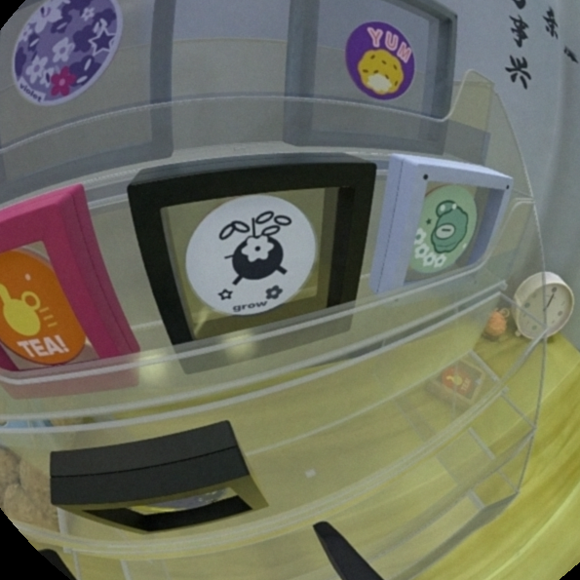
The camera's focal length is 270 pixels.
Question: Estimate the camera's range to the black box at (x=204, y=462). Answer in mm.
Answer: 63

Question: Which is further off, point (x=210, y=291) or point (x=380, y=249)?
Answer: point (x=380, y=249)

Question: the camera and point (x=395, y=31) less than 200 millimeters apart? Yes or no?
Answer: Yes.

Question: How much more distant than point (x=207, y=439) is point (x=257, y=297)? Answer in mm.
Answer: 22

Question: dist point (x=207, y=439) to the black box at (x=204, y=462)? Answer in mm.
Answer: 8

